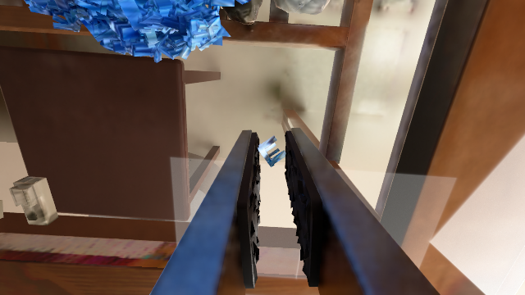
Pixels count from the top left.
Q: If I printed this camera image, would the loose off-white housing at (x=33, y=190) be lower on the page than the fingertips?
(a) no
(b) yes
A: b
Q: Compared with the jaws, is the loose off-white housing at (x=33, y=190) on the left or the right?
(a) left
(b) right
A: a
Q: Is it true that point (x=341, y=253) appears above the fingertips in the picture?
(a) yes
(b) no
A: b
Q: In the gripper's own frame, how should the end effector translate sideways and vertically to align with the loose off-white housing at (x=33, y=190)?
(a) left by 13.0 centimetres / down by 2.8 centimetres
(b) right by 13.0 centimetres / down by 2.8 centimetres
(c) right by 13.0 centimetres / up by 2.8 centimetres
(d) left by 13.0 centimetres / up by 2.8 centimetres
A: a
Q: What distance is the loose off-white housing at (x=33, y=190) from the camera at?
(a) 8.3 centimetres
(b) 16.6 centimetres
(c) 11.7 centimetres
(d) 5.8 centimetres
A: c
